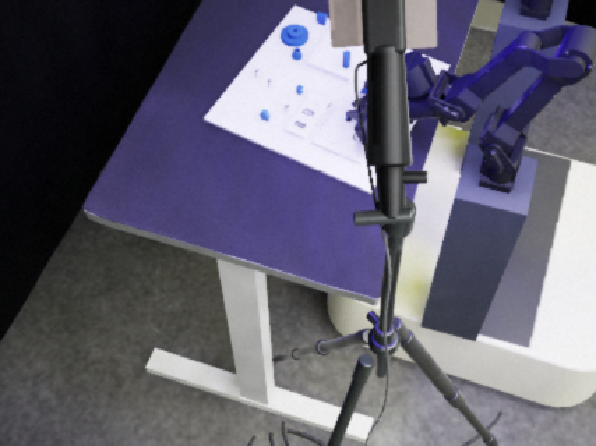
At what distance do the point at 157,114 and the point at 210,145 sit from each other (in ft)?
0.459

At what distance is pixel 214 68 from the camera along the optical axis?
177.6 cm

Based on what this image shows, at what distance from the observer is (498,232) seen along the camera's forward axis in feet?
5.372

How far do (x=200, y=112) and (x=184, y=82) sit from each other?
0.295 feet

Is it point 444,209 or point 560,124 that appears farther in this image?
point 560,124

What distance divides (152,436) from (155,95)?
97.4cm

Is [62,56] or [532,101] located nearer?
[532,101]

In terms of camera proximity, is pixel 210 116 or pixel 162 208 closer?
pixel 162 208

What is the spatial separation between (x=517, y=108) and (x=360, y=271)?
39.8 centimetres

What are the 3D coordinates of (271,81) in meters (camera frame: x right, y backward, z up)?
(-0.055, -1.723, 0.296)

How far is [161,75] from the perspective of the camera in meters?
1.765

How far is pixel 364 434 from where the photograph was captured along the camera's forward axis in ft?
7.161

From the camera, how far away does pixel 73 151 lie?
2.472 meters

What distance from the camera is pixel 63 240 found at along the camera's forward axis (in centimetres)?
255.7

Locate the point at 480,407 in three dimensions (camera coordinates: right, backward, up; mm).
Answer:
(501, -2253, -507)

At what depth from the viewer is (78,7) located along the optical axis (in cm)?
225.1

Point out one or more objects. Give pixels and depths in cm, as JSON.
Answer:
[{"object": "light stand", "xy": [385, 52], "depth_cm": 93.3}]

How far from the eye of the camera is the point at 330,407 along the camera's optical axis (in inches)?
87.54
